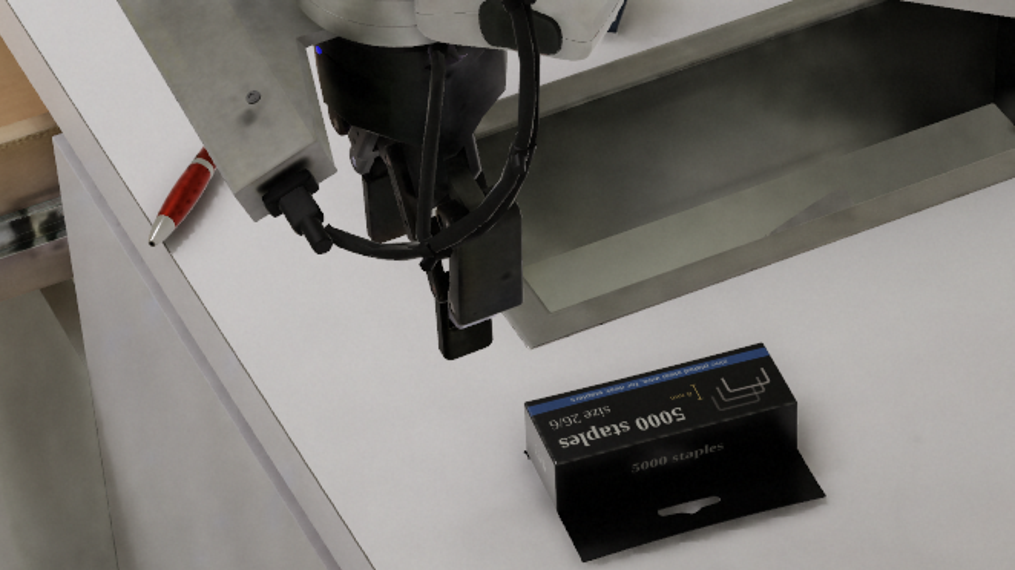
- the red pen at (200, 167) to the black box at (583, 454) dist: 0.28 metres
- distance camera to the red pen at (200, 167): 1.84 metres
